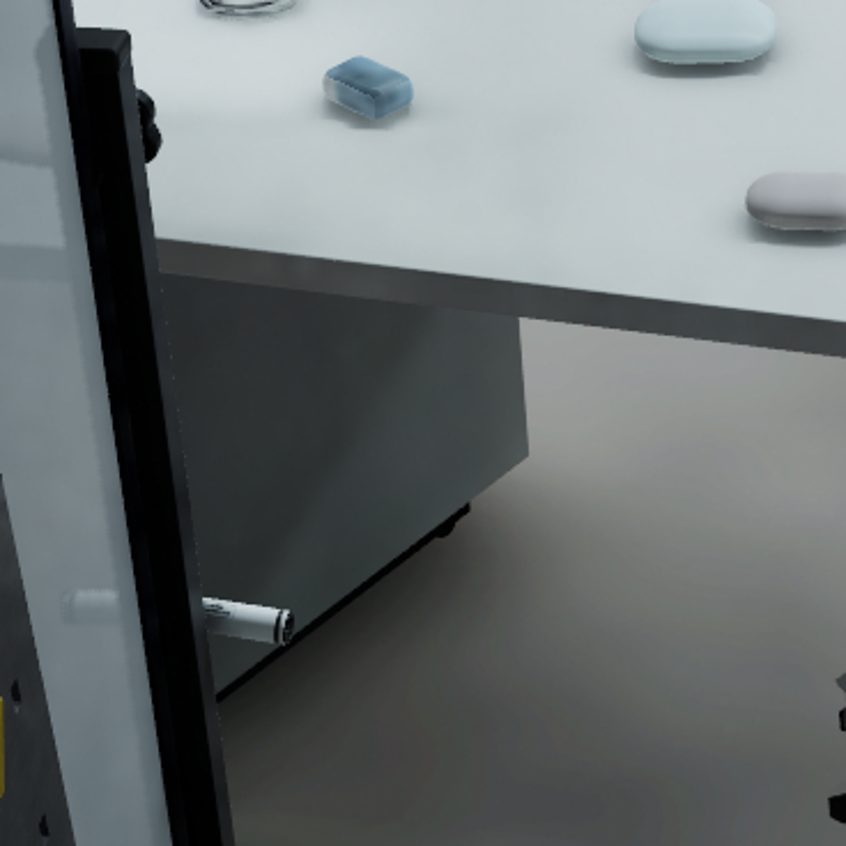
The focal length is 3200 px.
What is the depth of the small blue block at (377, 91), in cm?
209.4
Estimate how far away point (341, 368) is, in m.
2.658
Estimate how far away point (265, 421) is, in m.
2.602
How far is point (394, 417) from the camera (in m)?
2.742
